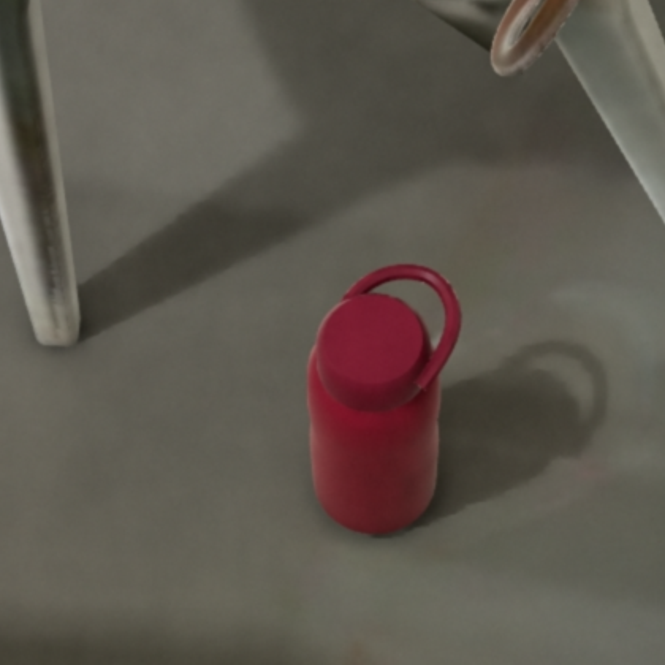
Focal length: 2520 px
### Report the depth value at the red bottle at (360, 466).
I'd estimate 1.28 m.

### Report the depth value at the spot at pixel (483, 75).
I'd estimate 1.50 m.

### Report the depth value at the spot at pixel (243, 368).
I'd estimate 1.41 m.

